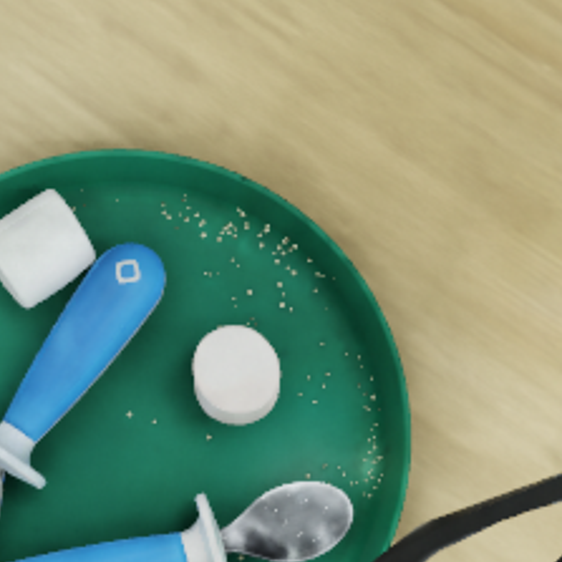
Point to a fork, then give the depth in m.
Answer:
(124, 283), 0.964 m

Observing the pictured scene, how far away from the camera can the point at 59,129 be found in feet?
3.275

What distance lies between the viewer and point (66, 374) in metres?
0.959

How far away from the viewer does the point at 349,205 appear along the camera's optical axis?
3.264 feet

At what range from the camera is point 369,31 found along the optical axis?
1.007m

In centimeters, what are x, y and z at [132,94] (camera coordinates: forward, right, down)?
(100.1, -4.9, -6.2)

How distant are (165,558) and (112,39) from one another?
177 millimetres

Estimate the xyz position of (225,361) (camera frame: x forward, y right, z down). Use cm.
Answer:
(95.0, -1.7, 2.5)

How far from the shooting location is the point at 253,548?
959mm

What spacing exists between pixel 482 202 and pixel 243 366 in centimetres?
10.5

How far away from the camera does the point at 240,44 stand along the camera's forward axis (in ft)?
3.297

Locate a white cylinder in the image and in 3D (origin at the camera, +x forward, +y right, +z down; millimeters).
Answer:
(26,248), at (959, -80, -10)

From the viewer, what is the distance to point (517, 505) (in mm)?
507

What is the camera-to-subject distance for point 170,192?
0.989 metres

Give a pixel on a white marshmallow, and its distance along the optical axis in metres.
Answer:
(253, 369), 0.950 metres
